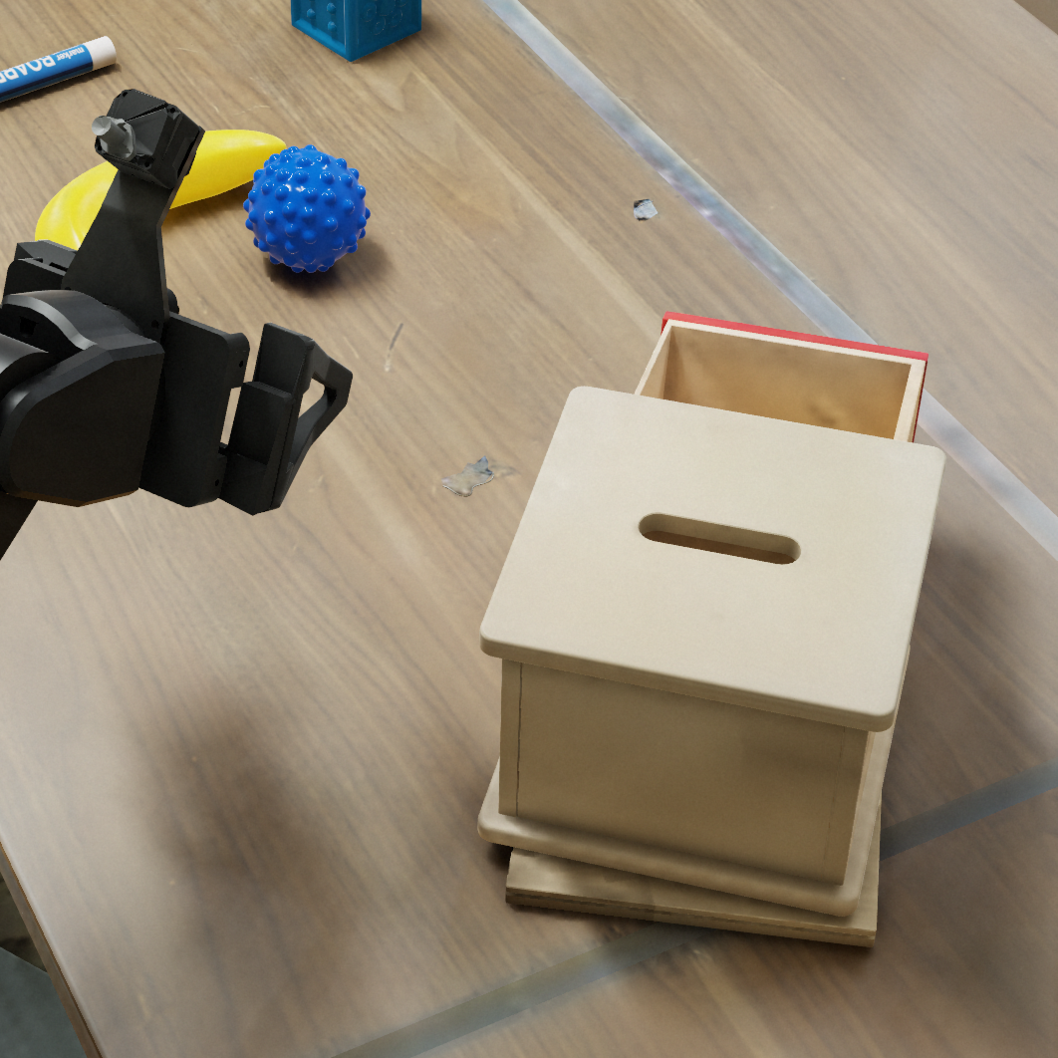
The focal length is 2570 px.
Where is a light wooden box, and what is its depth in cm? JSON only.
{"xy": [737, 695], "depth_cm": 90.3}
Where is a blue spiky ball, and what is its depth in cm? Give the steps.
Location: (283, 208)
Endpoints: (252, 188), (365, 232)
Span in the image = √((365 − 252)² + (232 − 188)²) = 121 px
Real span ≈ 6.1 cm
Distance = focal length × real span / span in the image = 2570 × 6.1 / 121 = 129.6 cm
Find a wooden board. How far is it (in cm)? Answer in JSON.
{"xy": [594, 883], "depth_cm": 98.0}
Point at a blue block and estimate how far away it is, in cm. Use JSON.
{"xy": [362, 4], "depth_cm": 141.9}
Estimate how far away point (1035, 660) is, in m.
1.084
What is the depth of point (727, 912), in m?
0.970
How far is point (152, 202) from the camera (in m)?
0.909
